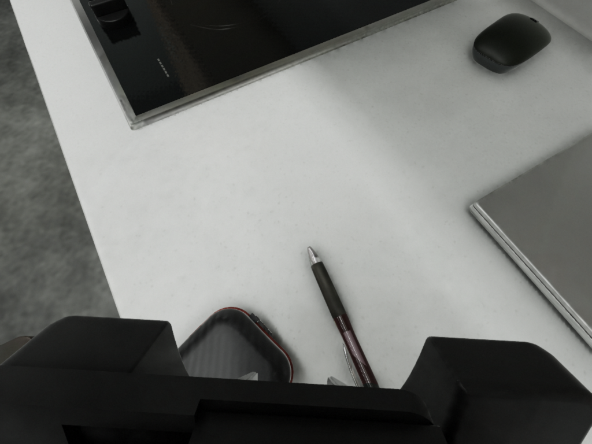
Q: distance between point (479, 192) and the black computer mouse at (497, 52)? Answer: 0.172 meters
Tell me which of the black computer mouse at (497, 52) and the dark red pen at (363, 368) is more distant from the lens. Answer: the black computer mouse
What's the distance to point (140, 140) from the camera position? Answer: 0.290 meters
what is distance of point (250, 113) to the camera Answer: 0.306 meters
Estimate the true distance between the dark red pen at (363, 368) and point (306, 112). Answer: 0.249 meters
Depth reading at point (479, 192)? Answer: 0.273 meters
